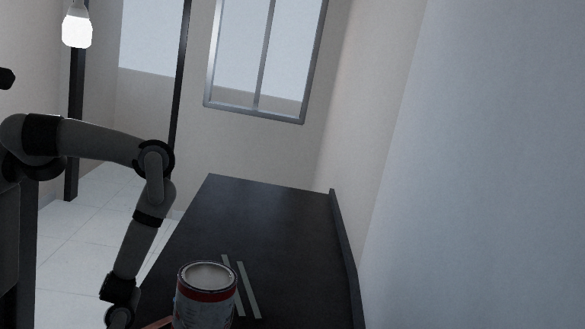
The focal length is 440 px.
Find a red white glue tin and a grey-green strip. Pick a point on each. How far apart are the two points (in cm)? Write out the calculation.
Red white glue tin: at (199, 305), depth: about 101.8 cm
Grey-green strip: at (244, 279), depth: about 148.3 cm
Offset in the image plane: about 8.0 cm
Depth offset = 148.3 - 101.8 = 46.5 cm
Straight-line distance = sqrt(offset in the image plane^2 + depth offset^2) = sqrt(8.0^2 + 46.5^2) = 47.2 cm
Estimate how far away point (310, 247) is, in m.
1.82
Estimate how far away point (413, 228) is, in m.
1.01
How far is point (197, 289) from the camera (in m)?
1.02
